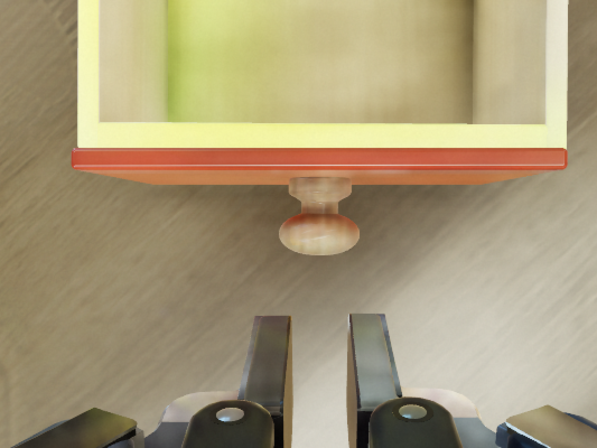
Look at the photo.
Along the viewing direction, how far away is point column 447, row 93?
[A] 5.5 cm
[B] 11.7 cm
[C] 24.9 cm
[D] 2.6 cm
[C] 24.9 cm
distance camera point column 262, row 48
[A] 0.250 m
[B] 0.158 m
[A] 0.250 m
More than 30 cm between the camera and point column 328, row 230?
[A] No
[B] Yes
[A] No
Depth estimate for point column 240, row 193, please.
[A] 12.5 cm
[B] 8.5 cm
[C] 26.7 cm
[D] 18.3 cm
[C] 26.7 cm
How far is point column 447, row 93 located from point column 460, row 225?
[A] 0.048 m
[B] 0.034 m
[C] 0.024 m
[A] 0.048 m
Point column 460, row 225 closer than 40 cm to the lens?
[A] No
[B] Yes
[B] Yes
